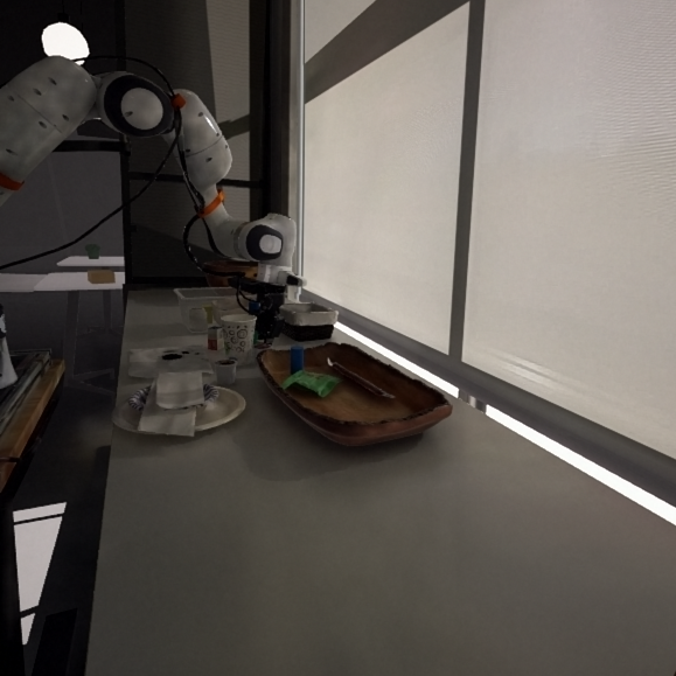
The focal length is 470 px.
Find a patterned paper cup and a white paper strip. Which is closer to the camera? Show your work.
Patterned paper cup: pixel (241, 330), depth: about 113.5 cm
White paper strip: pixel (167, 396), depth: about 82.5 cm
Comparison: 82.5 < 113.5
Answer: white paper strip
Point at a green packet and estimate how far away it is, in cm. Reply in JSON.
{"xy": [318, 384], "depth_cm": 94.7}
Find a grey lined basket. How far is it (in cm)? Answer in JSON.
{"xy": [320, 320], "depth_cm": 141.4}
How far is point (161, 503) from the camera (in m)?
0.596
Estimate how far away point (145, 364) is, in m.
1.127
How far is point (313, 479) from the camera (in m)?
0.667
